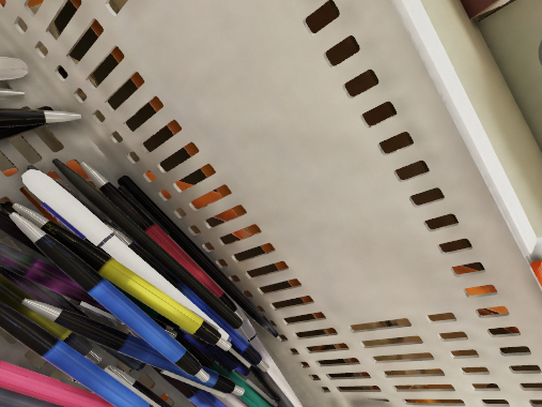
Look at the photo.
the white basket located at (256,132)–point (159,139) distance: 71.1 centimetres
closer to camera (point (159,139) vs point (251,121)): point (251,121)
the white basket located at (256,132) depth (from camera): 22.6 centimetres
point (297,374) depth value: 34.5 centimetres
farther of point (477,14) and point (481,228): point (477,14)
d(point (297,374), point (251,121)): 21.7 centimetres
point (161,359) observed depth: 28.5 centimetres
